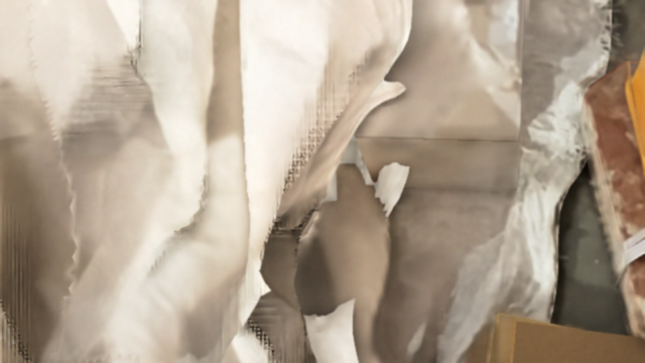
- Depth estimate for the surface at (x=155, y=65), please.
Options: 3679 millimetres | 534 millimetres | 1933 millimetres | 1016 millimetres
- 534 millimetres
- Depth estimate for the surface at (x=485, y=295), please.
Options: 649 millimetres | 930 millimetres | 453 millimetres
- 649 millimetres
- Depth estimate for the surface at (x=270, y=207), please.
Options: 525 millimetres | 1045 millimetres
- 525 millimetres
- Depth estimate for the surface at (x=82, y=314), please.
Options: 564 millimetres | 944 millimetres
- 564 millimetres
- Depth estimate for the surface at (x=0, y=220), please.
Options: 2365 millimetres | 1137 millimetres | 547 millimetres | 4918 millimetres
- 547 millimetres
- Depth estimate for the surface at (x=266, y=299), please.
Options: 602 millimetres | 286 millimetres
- 602 millimetres
